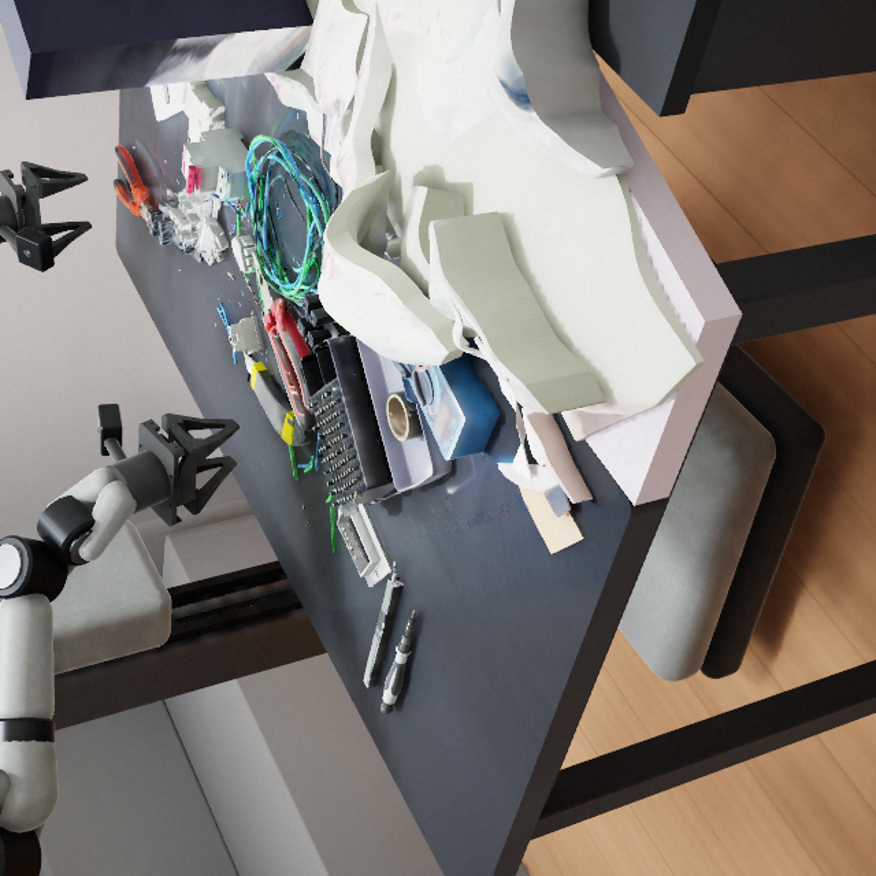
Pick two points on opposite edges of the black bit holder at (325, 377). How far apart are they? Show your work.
Real size: about 15.8 cm
Edge pixels: (321, 342), (364, 502)
Apparent size = sqrt((364 - 321)^2 + (502 - 342)^2) = 166 px
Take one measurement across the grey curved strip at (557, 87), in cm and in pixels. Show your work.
Real size: about 7.0 cm
Edge pixels: (498, 104), (599, 76)
Apparent size = sqrt((599 - 498)^2 + (104 - 76)^2) = 105 px
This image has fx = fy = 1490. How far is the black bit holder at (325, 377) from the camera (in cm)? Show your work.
Depth = focal length * real size / apparent size = 1490 * 15.8 / 166 = 141.8 cm
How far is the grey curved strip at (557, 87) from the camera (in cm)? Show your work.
Depth = focal length * real size / apparent size = 1490 * 7.0 / 105 = 99.3 cm
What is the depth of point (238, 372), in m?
1.778
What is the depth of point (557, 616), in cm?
119.8
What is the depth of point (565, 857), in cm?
303.8
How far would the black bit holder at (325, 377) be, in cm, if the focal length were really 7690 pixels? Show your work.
Depth = focal length * real size / apparent size = 7690 * 15.8 / 166 = 731.9 cm
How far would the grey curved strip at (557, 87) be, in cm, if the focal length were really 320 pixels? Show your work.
Depth = focal length * real size / apparent size = 320 * 7.0 / 105 = 21.3 cm
